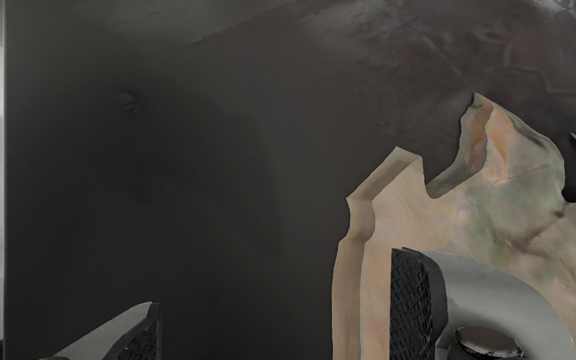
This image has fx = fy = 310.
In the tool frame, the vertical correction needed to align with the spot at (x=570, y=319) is 1.9 centimeters down.
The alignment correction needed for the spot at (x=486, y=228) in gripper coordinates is 10.2 centimeters to the right and 1.7 centimeters up.
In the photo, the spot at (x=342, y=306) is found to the right of the gripper.
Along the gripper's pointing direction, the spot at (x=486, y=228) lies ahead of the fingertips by 5.8 centimeters.
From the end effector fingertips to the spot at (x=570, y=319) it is 13.5 centimeters.
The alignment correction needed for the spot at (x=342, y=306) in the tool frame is 3.0 centimeters to the right and 2.0 centimeters down.
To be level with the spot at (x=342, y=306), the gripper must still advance 5.2 centimeters.
